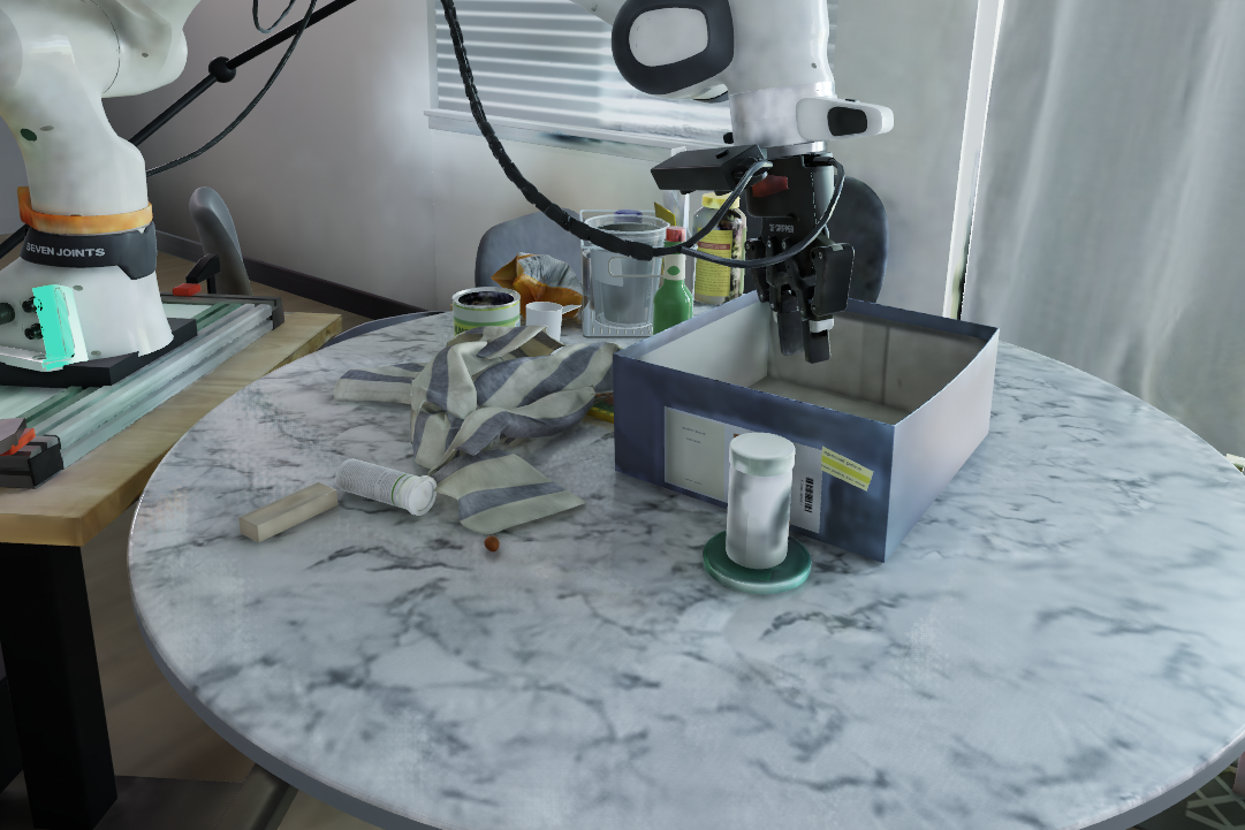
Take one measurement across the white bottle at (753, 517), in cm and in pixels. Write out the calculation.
Actual span ≈ 4.7 cm
Edge pixels: (726, 516), (788, 519)
Span in pixels = √((788 − 726)² + (519 − 516)²) = 62 px
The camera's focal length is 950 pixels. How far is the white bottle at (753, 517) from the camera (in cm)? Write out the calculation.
Depth = focal length × actual span ÷ span in pixels = 950 × 4.7 ÷ 62 = 72.0 cm
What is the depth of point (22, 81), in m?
0.91
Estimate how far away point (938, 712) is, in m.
0.59
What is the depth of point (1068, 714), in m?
0.59
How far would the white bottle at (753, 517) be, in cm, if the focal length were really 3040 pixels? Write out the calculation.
Depth = focal length × actual span ÷ span in pixels = 3040 × 4.7 ÷ 62 = 230.5 cm
